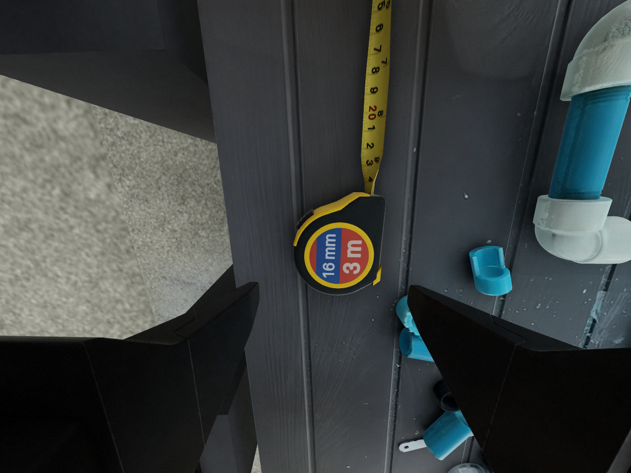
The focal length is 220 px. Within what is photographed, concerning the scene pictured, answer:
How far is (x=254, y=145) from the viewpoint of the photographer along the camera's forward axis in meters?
0.149

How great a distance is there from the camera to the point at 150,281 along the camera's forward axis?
3.264 feet

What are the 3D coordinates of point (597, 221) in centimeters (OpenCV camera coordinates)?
(16.0, -0.9, 12.6)

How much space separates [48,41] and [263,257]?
0.615 feet

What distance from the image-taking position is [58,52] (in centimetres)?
13.7

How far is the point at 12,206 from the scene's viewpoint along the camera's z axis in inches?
35.36

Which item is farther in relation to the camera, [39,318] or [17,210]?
[39,318]

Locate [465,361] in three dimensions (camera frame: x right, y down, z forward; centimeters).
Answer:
(4.8, 4.0, 7.1)

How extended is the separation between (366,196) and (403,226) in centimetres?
5.2

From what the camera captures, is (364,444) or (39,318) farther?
(39,318)

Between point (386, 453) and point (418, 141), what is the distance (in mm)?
296

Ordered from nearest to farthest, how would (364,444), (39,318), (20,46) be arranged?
(20,46) → (364,444) → (39,318)

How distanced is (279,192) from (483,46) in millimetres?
154

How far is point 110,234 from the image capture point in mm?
935

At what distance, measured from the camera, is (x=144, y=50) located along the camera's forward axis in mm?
137

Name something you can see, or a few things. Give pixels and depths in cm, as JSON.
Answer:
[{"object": "blue pipe assembly", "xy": [561, 233], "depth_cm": 13.4}, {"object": "tape measure", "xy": [337, 251], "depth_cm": 13.2}]

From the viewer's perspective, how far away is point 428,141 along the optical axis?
14.7cm

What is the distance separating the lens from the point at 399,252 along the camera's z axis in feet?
0.551
